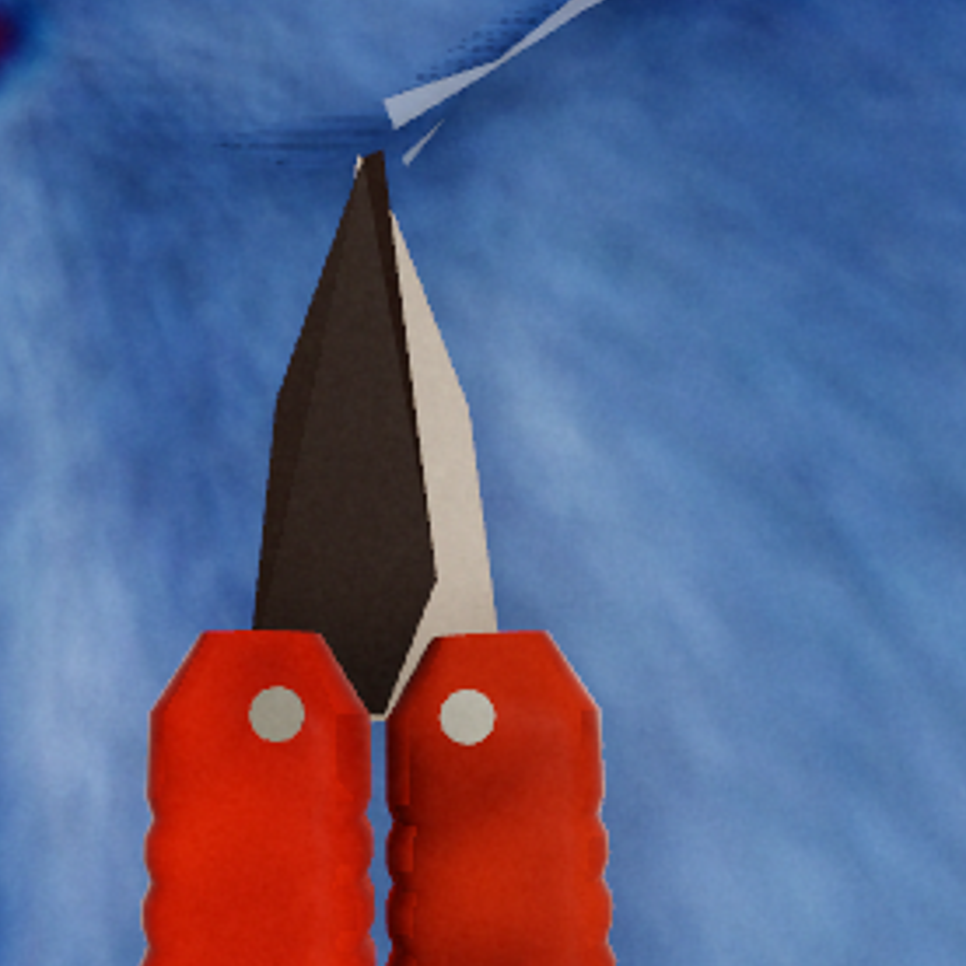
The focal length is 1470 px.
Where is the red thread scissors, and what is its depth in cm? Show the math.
Position in the image: (348, 477)
Endpoints: (147, 764), (604, 764)
Apparent size = 604 − 147 = 457 px
Physical size ≈ 2.2 cm
Depth = focal length × physical size / apparent size = 1470 × 2.2 / 457 = 7.1 cm
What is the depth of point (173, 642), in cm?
9.7
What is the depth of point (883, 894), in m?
0.069
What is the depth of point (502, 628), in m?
0.087
